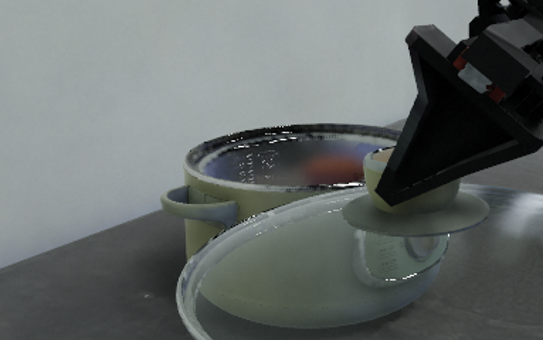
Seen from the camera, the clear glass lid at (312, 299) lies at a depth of 0.216 metres.
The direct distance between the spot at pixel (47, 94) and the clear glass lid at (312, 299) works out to 0.544 metres.
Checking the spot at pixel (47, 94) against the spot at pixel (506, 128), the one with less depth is the spot at pixel (506, 128).
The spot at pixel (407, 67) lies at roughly 1.321 metres from the camera.
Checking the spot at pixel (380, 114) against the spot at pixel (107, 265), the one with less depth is the spot at pixel (107, 265).
